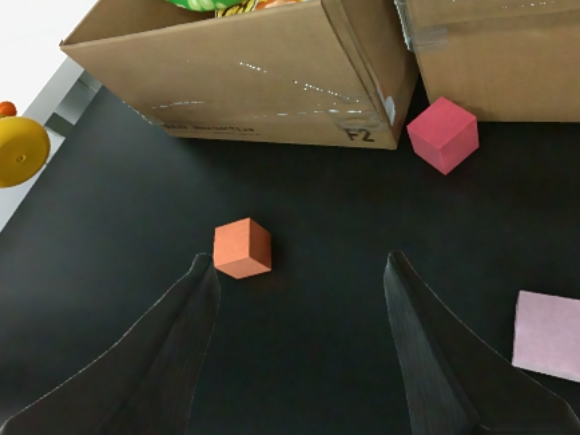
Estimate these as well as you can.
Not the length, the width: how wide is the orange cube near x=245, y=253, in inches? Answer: I'd say 1.9 in.
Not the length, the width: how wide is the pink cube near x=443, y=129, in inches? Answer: I'd say 2.0 in.
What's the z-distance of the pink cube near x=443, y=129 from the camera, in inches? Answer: Maybe 10.2 in.
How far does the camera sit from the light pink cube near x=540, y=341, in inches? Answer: It's about 7.1 in away.
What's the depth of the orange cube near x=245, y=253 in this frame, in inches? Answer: Depth: 11.1 in.
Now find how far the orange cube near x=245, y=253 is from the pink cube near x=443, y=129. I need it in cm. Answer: Around 17.5 cm, point to point.
